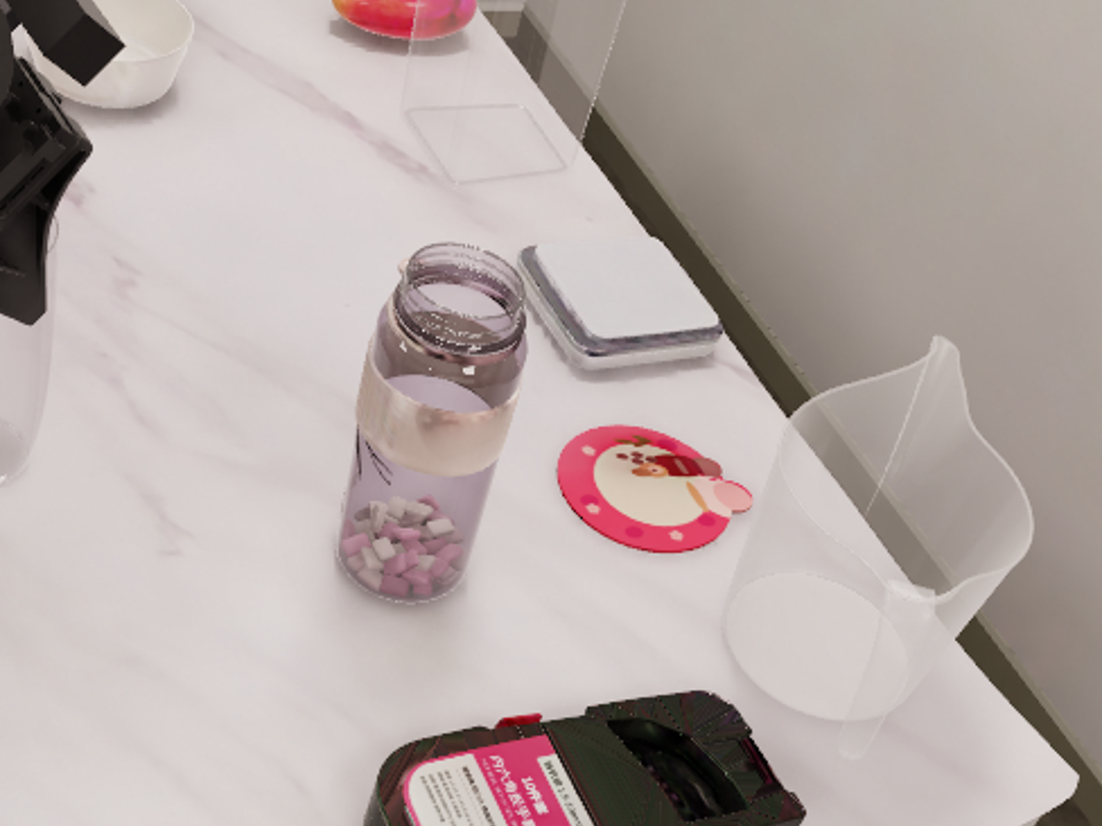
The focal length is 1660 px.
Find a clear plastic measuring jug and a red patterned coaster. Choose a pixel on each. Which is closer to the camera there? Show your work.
Clear plastic measuring jug: at (820, 626), depth ≈ 90.6 cm
Red patterned coaster: at (680, 502), depth ≈ 105.7 cm
Depths: 90.6 < 105.7
Closer to the camera: clear plastic measuring jug
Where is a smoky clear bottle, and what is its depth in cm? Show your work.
Position in the image: (416, 529)
Opposite edges: (386, 600), (474, 246)
Size in pixels = √((474 - 386)² + (600 - 246)²) = 365 px
Physical size ≈ 20.5 cm
Depth = focal length × physical size / size in pixels = 1660 × 20.5 / 365 = 93.2 cm
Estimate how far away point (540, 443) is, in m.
1.06
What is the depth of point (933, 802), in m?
0.95
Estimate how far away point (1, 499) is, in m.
0.91
